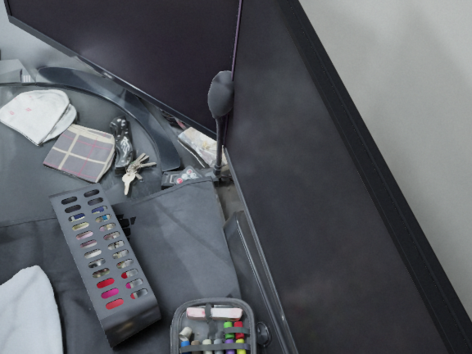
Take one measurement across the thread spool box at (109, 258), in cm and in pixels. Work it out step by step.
Physical size ≈ 8.0 cm
Endpoints: (79, 271), (132, 250)
Apparent size = sqrt((132 - 79)^2 + (271 - 250)^2) = 57 px
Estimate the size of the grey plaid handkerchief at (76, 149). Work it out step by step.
Physical size ≈ 11.4 cm
Endpoints: (55, 141), (113, 163)
Apparent size = sqrt((113 - 55)^2 + (163 - 141)^2) = 62 px
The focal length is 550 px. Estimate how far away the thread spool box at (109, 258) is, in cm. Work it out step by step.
Depth = focal length * physical size / apparent size = 550 * 8.0 / 57 = 77.2 cm
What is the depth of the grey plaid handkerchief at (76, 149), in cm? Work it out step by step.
Depth = focal length * physical size / apparent size = 550 * 11.4 / 62 = 101.1 cm
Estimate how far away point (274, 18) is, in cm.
60.3
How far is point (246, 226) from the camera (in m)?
0.89
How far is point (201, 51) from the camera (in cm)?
83.0
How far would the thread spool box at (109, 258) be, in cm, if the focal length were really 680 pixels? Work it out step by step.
Depth = focal length * physical size / apparent size = 680 * 8.0 / 57 = 95.4 cm
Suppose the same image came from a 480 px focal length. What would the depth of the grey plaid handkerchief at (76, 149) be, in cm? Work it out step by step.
Depth = focal length * physical size / apparent size = 480 * 11.4 / 62 = 88.3 cm
